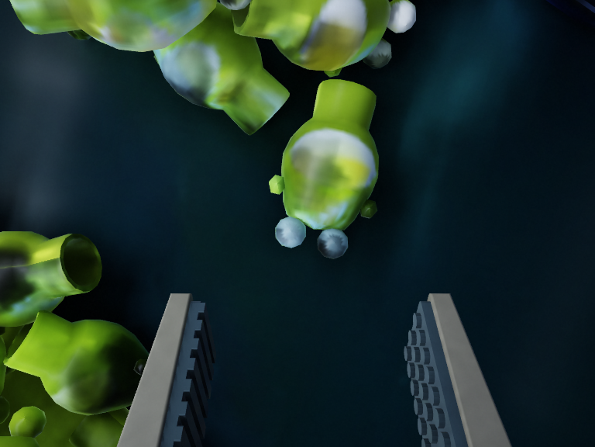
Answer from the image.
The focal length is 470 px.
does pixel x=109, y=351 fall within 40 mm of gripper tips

no

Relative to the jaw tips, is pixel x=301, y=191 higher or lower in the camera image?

Pixel x=301, y=191 is higher in the camera image.

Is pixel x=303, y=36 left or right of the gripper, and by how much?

1 mm left or so.

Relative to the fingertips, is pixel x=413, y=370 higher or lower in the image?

Pixel x=413, y=370 is lower in the image.

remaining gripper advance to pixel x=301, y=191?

Looks like 57 mm.

